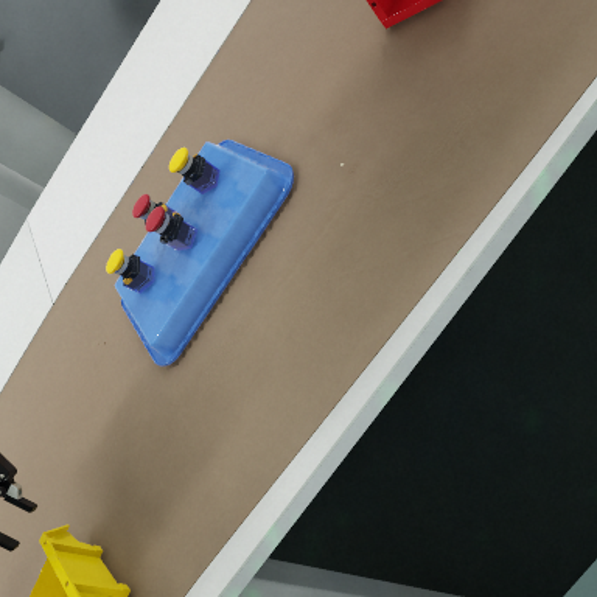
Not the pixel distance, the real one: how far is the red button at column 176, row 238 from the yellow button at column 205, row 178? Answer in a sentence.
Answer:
The actual distance between the red button at column 176, row 238 and the yellow button at column 205, row 178 is close to 10.2 centimetres.
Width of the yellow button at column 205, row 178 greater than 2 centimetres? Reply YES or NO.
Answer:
YES
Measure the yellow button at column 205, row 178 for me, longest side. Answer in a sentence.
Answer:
From one end to the other, the yellow button at column 205, row 178 is roughly 7.5 centimetres.
